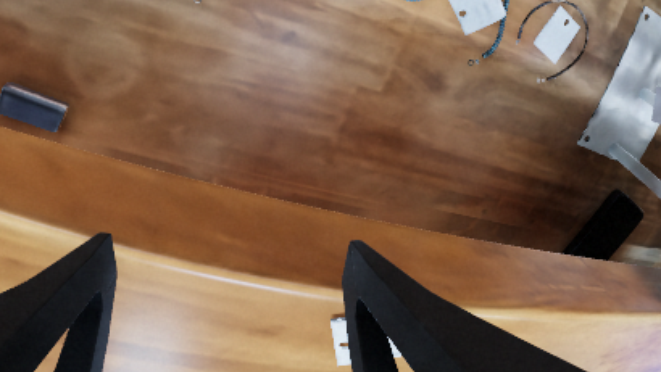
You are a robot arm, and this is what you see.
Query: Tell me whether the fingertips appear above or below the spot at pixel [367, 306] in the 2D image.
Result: above
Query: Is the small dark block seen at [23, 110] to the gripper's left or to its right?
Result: left
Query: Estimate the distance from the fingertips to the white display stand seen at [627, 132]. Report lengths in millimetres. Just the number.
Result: 435
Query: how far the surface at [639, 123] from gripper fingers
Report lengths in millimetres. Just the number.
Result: 444
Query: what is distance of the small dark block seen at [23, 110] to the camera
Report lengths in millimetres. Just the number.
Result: 324
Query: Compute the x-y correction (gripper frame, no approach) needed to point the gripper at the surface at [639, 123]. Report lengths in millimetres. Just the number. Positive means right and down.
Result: [374, 80]
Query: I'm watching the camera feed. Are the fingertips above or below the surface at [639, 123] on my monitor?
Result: below
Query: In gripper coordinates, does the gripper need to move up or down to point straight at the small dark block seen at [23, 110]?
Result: down
